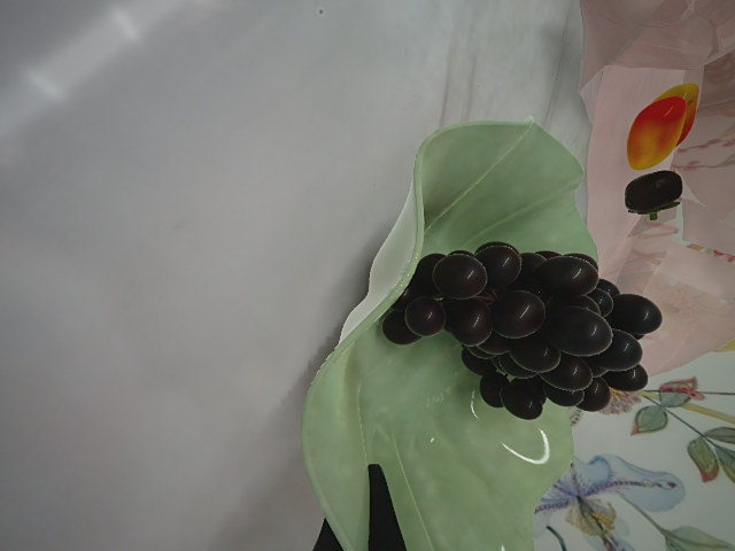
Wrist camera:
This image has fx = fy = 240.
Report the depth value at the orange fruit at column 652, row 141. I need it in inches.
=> 11.7 inches
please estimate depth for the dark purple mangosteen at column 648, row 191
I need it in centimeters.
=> 32.7 centimeters
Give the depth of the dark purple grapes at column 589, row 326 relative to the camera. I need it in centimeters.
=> 8.0 centimeters
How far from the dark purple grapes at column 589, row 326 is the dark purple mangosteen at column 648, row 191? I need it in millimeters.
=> 416 millimeters
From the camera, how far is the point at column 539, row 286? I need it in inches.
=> 3.9 inches
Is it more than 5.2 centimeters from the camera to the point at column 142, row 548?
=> yes
